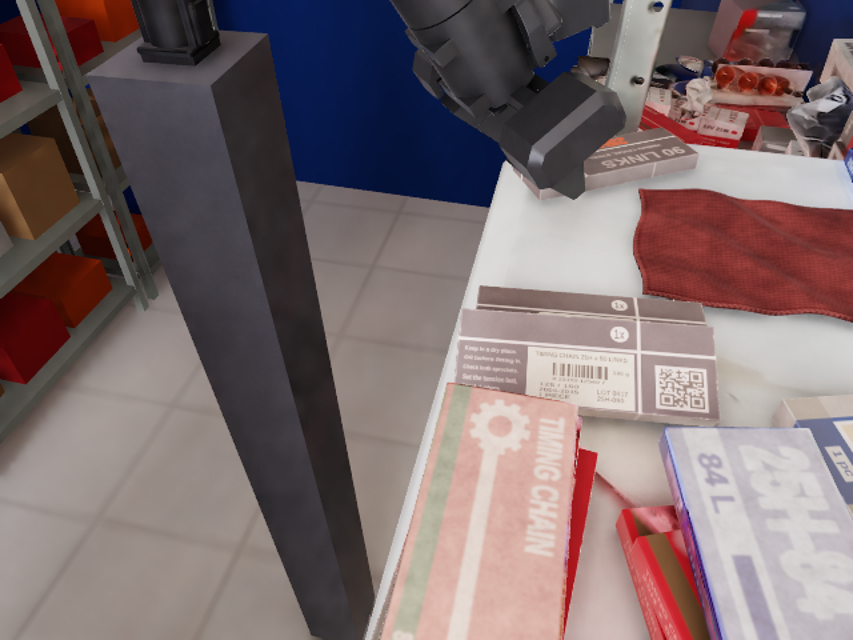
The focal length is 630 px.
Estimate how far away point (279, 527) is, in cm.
129.1
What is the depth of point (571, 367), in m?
0.32
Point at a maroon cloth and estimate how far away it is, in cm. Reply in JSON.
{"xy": [675, 247], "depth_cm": 41.2}
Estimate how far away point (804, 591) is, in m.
0.21
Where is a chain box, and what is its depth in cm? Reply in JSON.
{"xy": [477, 539], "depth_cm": 22.1}
